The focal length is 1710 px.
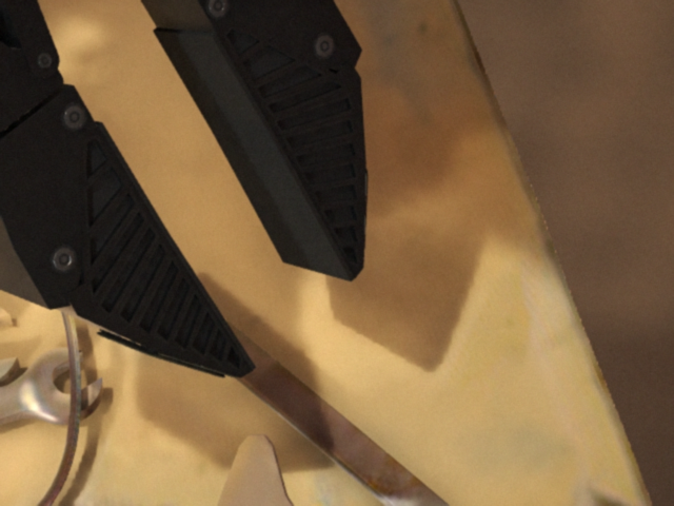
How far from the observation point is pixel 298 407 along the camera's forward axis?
0.40 m

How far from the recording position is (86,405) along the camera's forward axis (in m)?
0.40

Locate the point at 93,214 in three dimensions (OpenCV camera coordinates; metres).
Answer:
(-0.048, -0.008, 0.337)

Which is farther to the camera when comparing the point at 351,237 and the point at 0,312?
the point at 0,312

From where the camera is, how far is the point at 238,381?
0.41m

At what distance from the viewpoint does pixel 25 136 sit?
12.80 inches

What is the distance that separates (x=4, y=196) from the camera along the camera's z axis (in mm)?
325

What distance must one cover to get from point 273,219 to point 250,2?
0.183 ft

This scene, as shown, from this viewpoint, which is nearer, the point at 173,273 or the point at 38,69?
the point at 38,69

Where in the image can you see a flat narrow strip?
[388, 478]

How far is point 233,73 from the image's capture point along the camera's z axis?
1.148ft

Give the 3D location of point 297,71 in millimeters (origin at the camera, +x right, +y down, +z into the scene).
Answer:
(-8, -38, 360)

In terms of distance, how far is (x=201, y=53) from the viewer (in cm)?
35.5

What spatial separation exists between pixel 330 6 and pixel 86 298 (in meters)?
0.08

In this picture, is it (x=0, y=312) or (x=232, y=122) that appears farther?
(x=0, y=312)

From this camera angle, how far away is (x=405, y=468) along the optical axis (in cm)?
39.7

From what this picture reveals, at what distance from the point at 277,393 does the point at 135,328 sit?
68 millimetres
